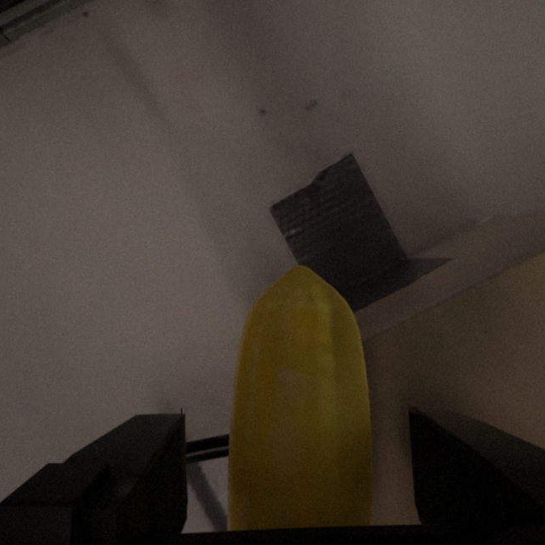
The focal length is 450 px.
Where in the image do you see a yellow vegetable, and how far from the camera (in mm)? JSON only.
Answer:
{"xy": [305, 351], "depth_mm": 90}

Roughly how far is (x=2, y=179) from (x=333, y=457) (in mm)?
210

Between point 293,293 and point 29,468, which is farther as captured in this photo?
point 29,468

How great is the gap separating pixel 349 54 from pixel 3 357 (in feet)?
0.750

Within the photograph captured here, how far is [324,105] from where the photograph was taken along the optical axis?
0.223m

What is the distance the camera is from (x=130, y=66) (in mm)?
218

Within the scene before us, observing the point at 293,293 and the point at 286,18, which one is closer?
the point at 293,293

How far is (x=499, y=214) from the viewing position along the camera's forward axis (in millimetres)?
228

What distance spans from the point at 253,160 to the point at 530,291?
0.460 feet

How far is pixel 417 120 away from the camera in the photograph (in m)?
0.225

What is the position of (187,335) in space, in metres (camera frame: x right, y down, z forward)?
(-0.042, 0.031, 0.223)

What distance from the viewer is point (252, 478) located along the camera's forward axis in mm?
92

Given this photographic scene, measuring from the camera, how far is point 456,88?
0.739ft

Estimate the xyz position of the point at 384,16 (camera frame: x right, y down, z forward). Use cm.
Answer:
(5.6, -12.8, 22.3)

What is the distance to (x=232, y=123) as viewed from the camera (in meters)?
0.221

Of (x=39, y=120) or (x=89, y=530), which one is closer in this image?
(x=89, y=530)

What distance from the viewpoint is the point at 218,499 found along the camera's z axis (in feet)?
0.743
